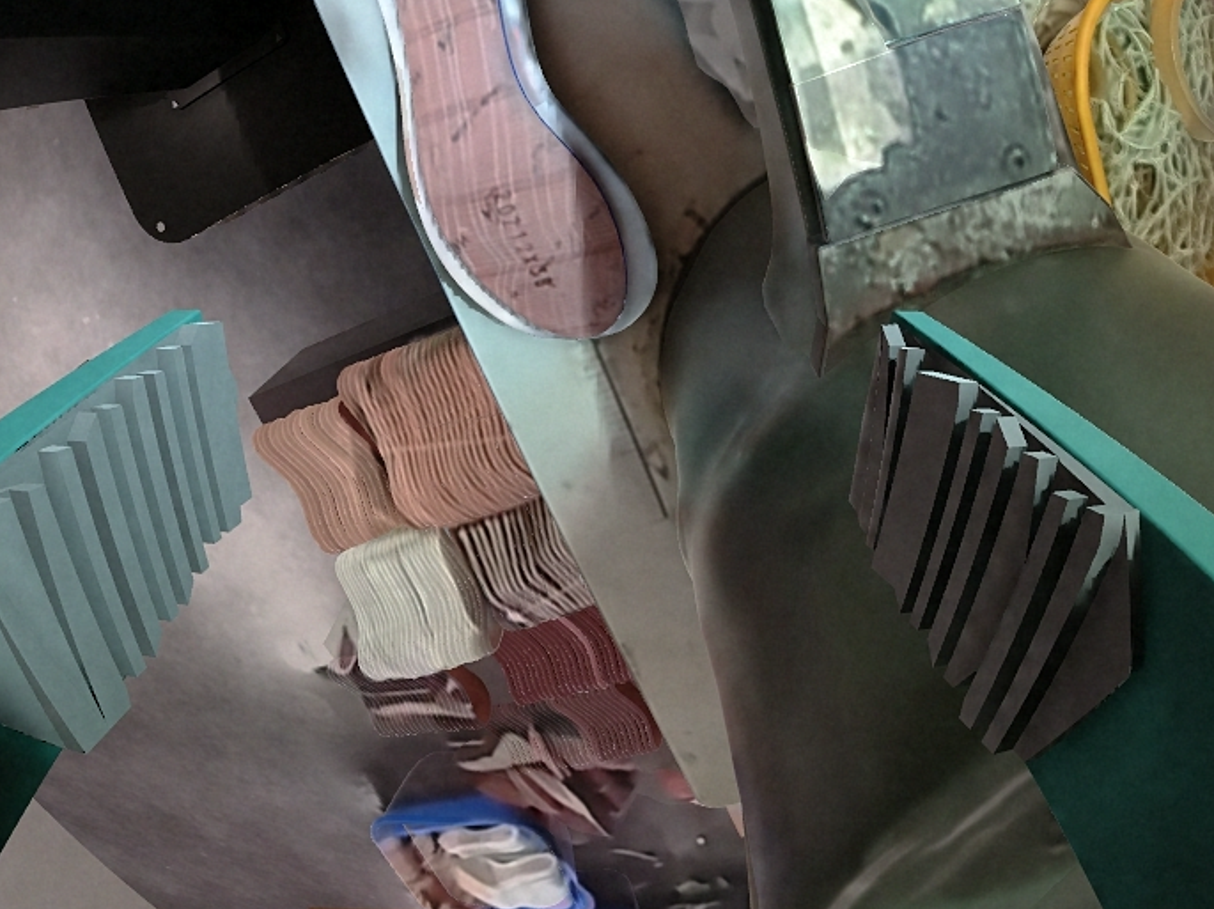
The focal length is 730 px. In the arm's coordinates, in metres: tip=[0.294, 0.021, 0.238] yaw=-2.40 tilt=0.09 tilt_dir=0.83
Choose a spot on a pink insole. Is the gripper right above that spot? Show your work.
Pink insole: at (461, 107)
Going straight down, the gripper lands at: (604, 165)
Offset right in the picture ≈ -0.065 m
Offset up in the picture ≈ 0.027 m
Picture right, in the arm's axes = (cos(yaw), sin(yaw)) = (cos(-2.40), sin(-2.40)) = (-0.737, -0.675)
Picture up, in the arm's axes = (-sin(yaw), cos(yaw)) = (0.675, -0.737)
Move = offset right × picture right + offset up × picture up = -0.065 × (-0.737, -0.675) + 0.027 × (0.675, -0.737) = (0.066, 0.024) m
New position = tip + move = (0.294, 0.021) + (0.066, 0.024) = (0.360, 0.045) m
Distance to move = √(0.066² + 0.024²) = 0.070 m
Lined up (within 0.02 m)? 0.070 ≥ 0.02, so no
